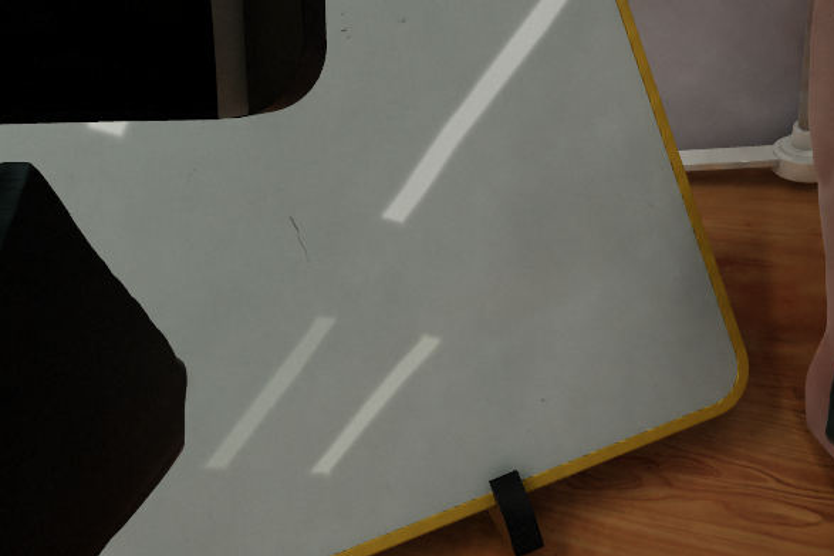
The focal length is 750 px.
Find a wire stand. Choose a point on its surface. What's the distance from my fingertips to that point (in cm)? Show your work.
Where the fingertips would meet: pixel (509, 344), depth ≈ 10.7 cm
Wire stand: pixel (513, 518), depth ≈ 32.9 cm
Ahead = object depth - fingertip depth = 32.9 - 10.7 = 22.2 cm
Right of the fingertips ≈ 1.1 cm
Down from the fingertips ≈ 11.1 cm
Distance = √(ahead² + right² + down²) = √(22.2² + 1.1² + 11.1²) = 24.8 cm
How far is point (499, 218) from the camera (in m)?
0.36
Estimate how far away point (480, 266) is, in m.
0.35
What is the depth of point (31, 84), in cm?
2.2
